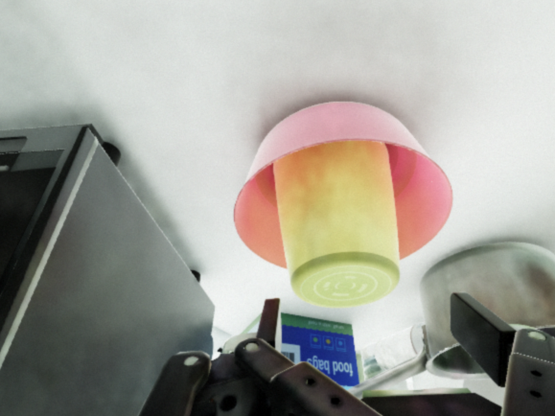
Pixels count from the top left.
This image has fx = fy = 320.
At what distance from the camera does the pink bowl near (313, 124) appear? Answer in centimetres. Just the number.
15.1
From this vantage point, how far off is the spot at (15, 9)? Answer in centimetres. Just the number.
14.6
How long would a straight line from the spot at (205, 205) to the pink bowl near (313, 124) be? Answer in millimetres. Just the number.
124
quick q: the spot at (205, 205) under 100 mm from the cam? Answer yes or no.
no
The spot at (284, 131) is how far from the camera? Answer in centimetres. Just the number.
16.2
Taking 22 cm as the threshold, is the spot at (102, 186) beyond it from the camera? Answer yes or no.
no
